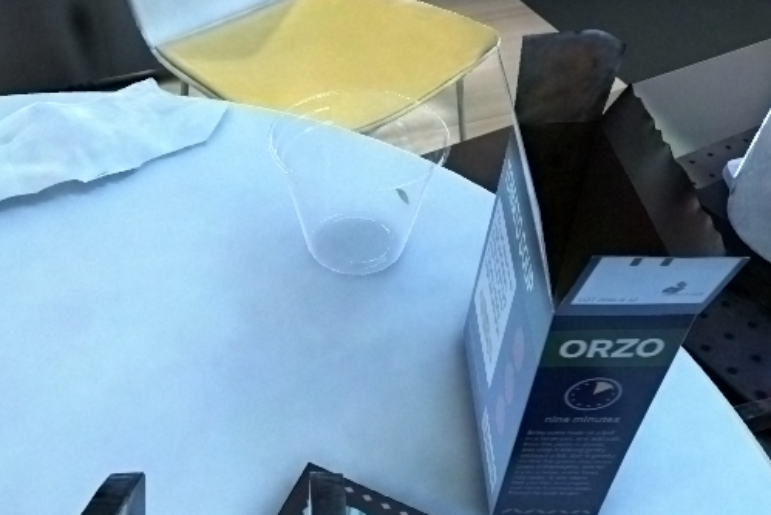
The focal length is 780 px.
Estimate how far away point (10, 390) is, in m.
0.38
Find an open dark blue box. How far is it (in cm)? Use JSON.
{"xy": [598, 238], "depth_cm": 32.1}
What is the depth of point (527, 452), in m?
0.29
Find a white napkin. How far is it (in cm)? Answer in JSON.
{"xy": [0, 153], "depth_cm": 48.7}
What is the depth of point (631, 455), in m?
0.35
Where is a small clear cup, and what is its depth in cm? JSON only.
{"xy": [362, 206], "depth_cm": 38.2}
